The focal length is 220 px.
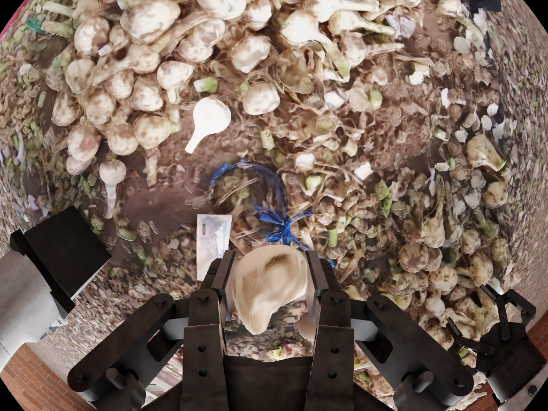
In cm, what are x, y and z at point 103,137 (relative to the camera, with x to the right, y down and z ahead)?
(-26.2, -10.5, 26.0)

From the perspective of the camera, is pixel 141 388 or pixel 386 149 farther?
pixel 386 149

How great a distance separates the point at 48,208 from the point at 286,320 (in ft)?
1.96

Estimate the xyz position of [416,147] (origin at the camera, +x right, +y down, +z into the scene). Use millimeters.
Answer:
(218, -89, 286)

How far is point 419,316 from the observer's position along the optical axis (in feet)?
1.08

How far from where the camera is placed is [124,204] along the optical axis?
1.098ft

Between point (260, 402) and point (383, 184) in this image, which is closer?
point (260, 402)

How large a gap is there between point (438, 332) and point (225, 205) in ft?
1.53

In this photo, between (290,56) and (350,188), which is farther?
(350,188)

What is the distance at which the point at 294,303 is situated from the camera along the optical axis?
1.219 feet

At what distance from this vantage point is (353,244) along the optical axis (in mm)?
323

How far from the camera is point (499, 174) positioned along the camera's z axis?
22.2 cm

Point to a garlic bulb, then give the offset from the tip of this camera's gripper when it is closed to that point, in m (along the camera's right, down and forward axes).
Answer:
(86,148), offset (-0.272, -0.120, 0.111)

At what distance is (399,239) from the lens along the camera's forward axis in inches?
12.64

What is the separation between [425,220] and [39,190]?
808 mm

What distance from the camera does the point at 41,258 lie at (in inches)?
8.51

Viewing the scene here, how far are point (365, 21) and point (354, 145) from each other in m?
0.18

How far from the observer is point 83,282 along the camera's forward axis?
0.27m
